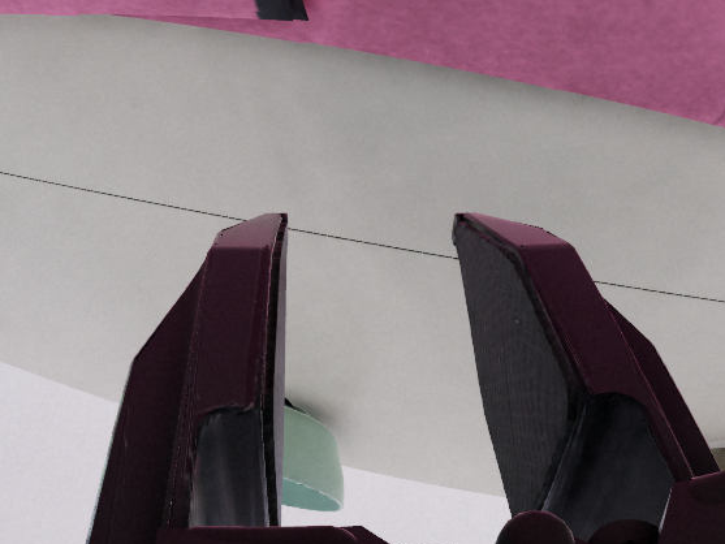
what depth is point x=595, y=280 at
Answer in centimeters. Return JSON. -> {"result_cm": 25.1}
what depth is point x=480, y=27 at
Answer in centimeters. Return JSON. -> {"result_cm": 15.1}
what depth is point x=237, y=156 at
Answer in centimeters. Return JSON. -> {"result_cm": 23.4}
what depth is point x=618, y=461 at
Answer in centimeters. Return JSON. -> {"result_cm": 6.1}
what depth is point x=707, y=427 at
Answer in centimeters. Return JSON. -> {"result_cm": 35.9}
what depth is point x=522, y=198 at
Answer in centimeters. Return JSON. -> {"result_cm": 21.8}
